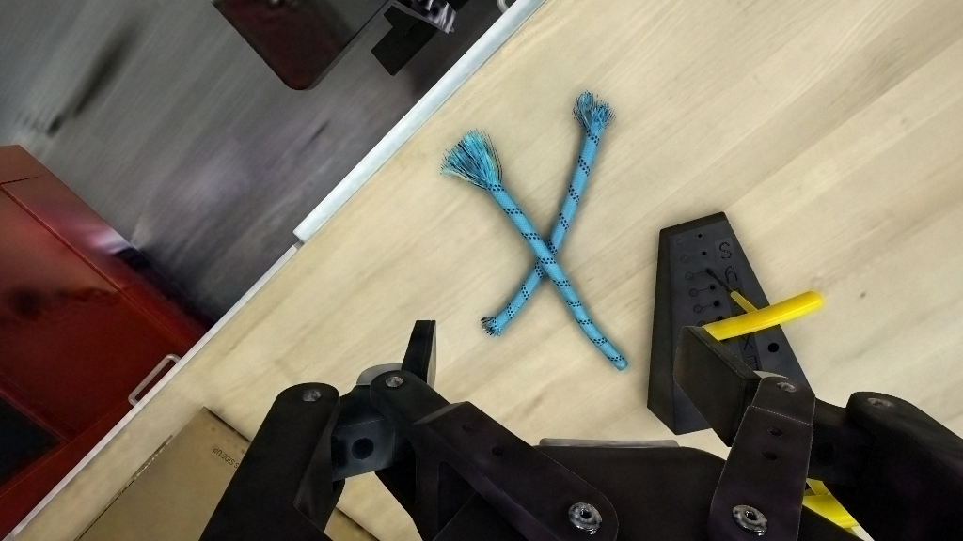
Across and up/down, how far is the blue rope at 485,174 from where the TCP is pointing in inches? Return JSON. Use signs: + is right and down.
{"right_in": -0.8, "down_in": -1.4}
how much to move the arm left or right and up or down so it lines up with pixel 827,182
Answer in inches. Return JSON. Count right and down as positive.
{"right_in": 10.9, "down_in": -1.2}
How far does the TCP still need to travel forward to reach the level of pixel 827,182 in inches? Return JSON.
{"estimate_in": 9.0}
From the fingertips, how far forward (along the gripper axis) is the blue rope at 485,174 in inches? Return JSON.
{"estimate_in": 9.3}
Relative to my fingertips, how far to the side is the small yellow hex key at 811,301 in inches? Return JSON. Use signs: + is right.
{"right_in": 7.8}
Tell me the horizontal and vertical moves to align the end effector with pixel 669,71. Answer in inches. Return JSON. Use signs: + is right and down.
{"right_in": 5.1, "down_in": -4.7}
